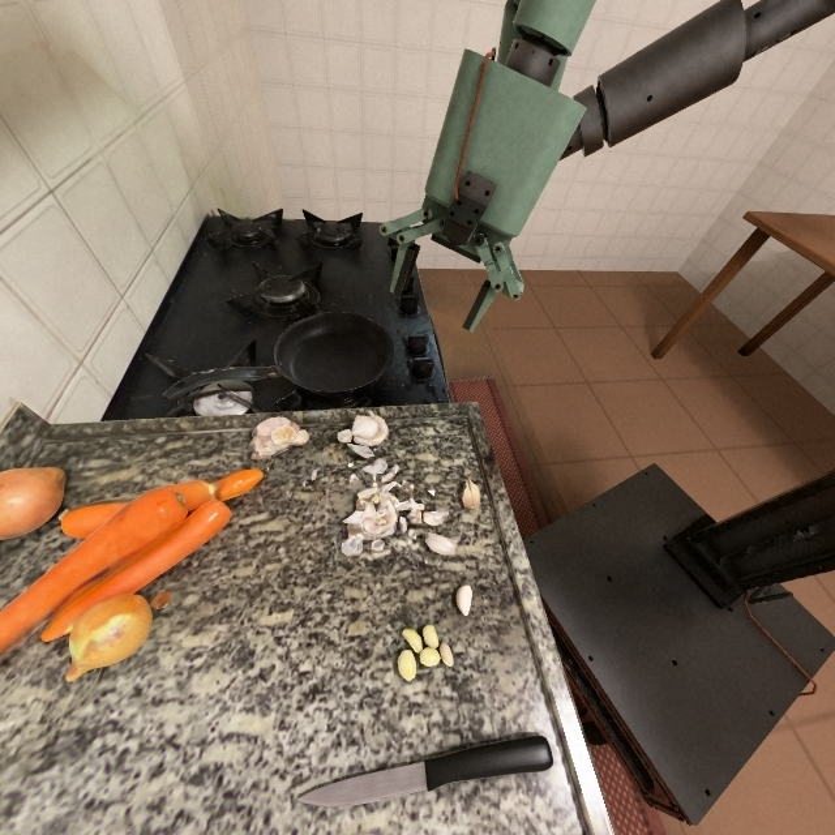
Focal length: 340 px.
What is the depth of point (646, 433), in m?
1.607
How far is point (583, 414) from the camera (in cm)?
164.6
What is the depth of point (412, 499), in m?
0.390
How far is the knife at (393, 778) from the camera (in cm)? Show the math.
Real size ≈ 18.7 cm
Opposite edges: (304, 795), (551, 750)
Apparent size = √((551 - 304)² + (795 - 750)²) = 251 px
Distance from the camera = focal length × real size / apparent size = 340 × 18.7 / 251 = 25.3 cm
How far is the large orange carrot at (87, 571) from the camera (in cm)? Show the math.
Real size ≈ 3.5 cm
Opposite edges: (72, 550), (97, 584)
Apparent size = √((97 - 72)² + (584 - 550)²) = 42 px
Distance from the camera = focal length × real size / apparent size = 340 × 3.5 / 42 = 28.3 cm
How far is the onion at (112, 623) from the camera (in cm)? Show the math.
Real size ≈ 4.8 cm
Opposite edges: (103, 600), (126, 657)
Apparent size = √((126 - 103)² + (657 - 600)²) = 61 px
Distance from the camera = focal length × real size / apparent size = 340 × 4.8 / 61 = 26.8 cm
